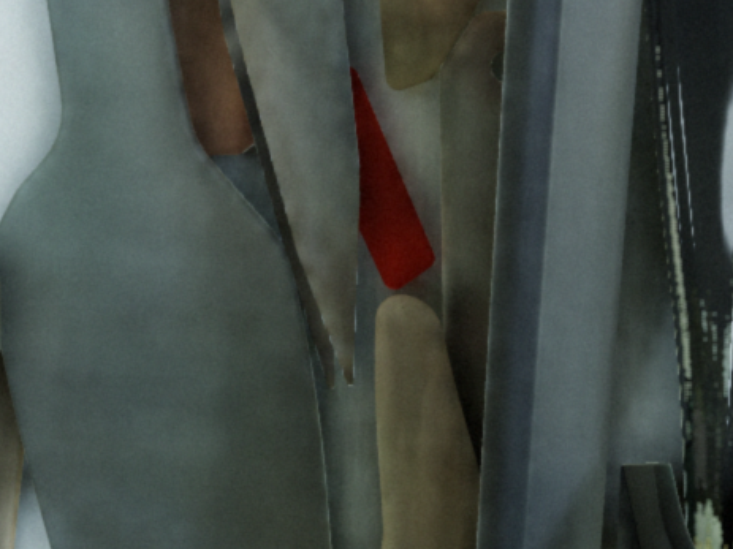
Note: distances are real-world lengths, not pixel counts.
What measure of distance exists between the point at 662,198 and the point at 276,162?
62 mm

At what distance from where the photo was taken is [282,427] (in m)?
0.18

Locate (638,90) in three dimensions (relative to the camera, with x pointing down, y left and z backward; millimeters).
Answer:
(-29, -43, -156)

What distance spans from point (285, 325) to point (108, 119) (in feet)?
0.14

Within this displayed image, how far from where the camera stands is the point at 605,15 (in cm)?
13.5

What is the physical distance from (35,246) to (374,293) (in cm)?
5.7

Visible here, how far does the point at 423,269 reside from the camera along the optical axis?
176mm

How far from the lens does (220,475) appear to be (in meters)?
0.19

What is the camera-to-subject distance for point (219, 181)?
0.17 meters

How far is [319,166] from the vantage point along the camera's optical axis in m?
0.17

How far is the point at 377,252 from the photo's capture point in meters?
0.18

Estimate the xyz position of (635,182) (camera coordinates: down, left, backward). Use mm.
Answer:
(-15, -43, -159)

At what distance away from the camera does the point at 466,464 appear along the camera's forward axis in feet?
0.57

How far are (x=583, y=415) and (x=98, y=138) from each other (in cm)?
9.1
